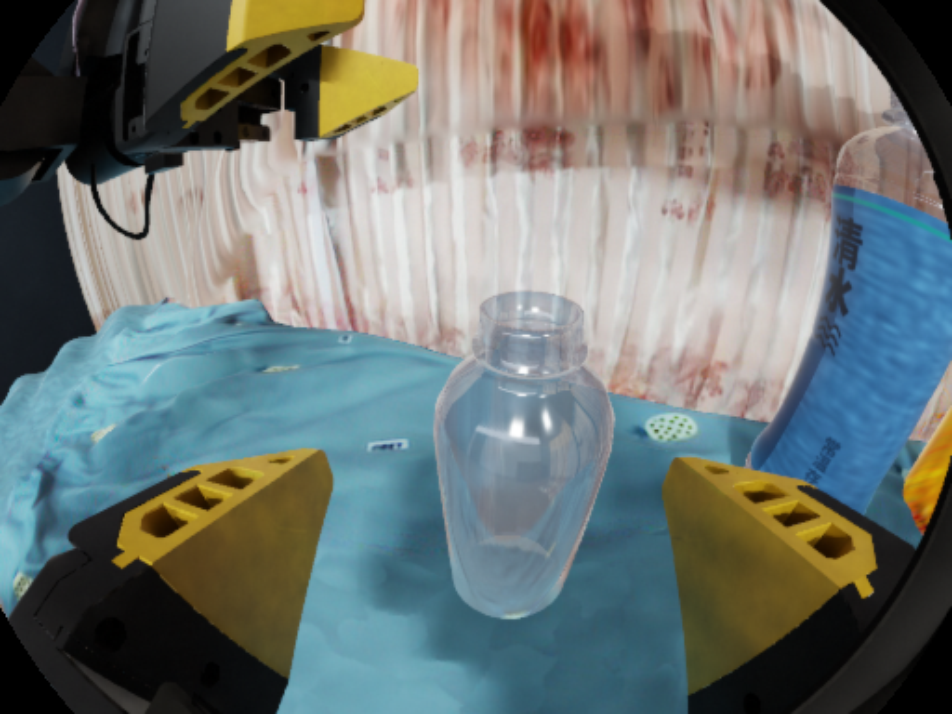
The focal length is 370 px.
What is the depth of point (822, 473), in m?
0.11
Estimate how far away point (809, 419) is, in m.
0.12
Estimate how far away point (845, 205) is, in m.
0.09
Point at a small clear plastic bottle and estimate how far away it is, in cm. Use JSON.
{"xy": [493, 467], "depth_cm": 8.1}
